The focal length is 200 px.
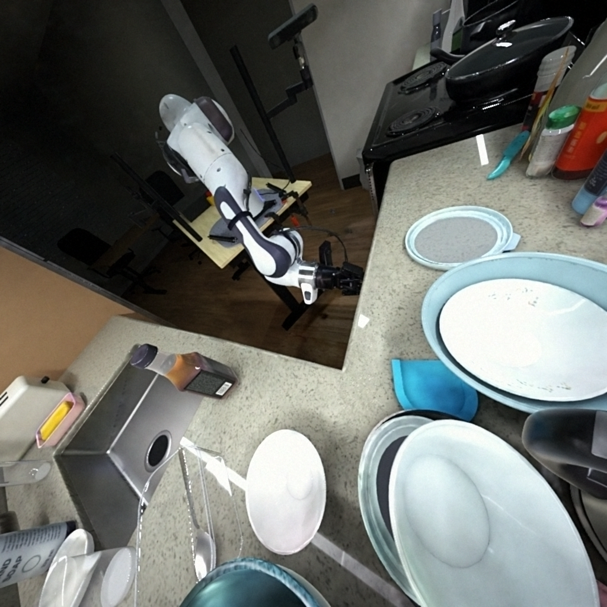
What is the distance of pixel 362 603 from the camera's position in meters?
0.234

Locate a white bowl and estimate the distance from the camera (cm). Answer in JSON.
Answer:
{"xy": [291, 489], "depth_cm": 31.7}

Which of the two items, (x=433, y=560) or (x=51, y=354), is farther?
(x=51, y=354)

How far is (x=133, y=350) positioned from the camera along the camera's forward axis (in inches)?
31.30

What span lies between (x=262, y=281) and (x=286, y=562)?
6.504 ft

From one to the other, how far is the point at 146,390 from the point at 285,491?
0.834 meters

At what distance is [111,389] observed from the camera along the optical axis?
747 mm

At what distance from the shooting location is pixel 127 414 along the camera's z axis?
79.3 centimetres

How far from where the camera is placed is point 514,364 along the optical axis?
28.3 centimetres

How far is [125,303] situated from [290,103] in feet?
4.441

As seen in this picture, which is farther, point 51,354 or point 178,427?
point 51,354

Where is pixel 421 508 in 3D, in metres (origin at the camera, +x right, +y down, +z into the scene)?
(0.122, 0.213, 0.204)

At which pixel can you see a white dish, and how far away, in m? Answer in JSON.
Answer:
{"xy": [502, 321], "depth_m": 0.316}

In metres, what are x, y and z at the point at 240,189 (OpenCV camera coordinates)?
(-0.157, -0.286, 0.493)

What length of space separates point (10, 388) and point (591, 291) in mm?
1554

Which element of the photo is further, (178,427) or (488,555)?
(178,427)

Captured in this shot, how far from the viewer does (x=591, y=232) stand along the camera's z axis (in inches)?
13.50

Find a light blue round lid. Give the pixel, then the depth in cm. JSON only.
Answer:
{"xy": [456, 232], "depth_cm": 45.3}

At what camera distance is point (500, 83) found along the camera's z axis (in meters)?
0.551

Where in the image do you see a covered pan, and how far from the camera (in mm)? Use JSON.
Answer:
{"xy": [480, 64], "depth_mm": 558}

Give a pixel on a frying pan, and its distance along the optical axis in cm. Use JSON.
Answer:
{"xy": [524, 71], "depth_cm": 52.5}

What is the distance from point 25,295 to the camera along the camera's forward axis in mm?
832
